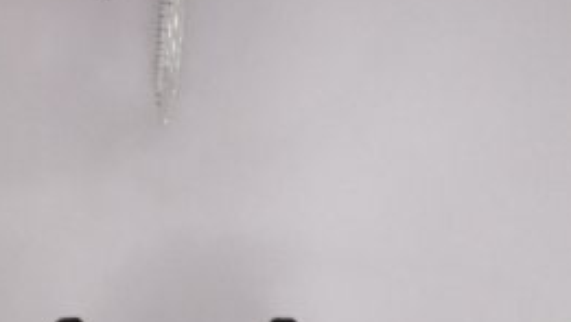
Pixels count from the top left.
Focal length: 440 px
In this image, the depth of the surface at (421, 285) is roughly 12.2 inches.
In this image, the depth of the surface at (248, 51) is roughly 9.1 inches.
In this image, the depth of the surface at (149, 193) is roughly 9.8 inches.
